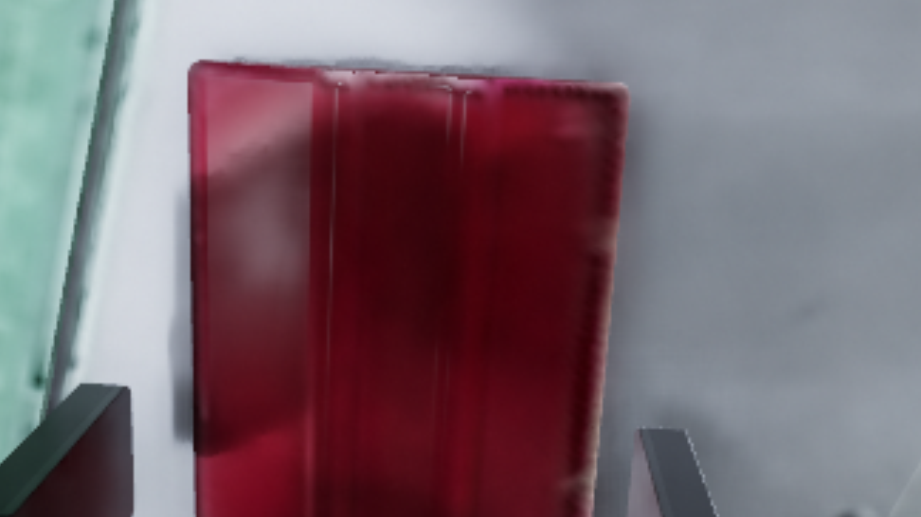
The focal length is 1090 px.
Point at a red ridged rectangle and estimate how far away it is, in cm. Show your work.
Position in the image: (376, 279)
Edge pixels: (193, 381), (602, 404)
Size in the image = sqrt((602 - 193)**2 + (404 - 381)**2) = 410 px
Real size ~ 6.2 cm
Distance from the camera = focal length * real size / size in the image = 1090 * 6.2 / 410 = 16.5 cm
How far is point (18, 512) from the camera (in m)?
0.12
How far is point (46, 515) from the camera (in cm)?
12.8
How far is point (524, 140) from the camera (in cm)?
15.2
